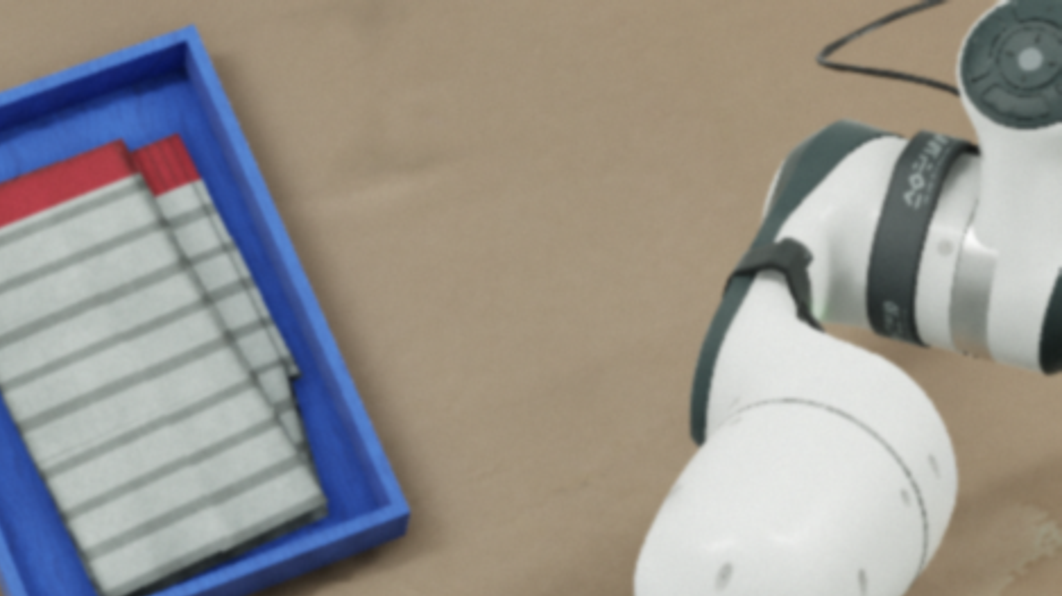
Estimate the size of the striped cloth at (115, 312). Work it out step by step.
Real span ≈ 25.5 cm
Edge pixels: (44, 165), (234, 557)
Apparent span = √((234 − 44)² + (557 − 165)²) = 436 px
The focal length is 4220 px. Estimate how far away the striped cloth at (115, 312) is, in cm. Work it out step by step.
Depth = focal length × real span / apparent span = 4220 × 25.5 / 436 = 246.8 cm
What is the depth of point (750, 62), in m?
2.47
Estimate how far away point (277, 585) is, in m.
2.34
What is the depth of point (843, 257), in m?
2.05
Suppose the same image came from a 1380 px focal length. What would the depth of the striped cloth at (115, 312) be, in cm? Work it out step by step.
Depth = focal length × real span / apparent span = 1380 × 25.5 / 436 = 80.7 cm
